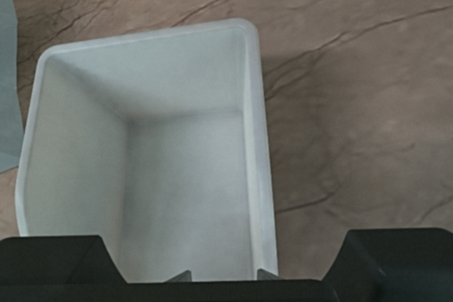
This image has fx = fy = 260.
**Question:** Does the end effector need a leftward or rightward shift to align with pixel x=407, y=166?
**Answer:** right

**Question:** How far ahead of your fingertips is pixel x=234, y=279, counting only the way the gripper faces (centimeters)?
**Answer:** 9.3 centimeters

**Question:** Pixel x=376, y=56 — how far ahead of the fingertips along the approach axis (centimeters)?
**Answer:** 24.3 centimeters

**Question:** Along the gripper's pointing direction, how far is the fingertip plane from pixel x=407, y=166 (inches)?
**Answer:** 5.8 inches

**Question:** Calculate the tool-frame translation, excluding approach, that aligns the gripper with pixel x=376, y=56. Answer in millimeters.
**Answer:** 198 millimeters to the right; 101 millimeters up

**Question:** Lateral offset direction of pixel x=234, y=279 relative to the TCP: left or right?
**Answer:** right

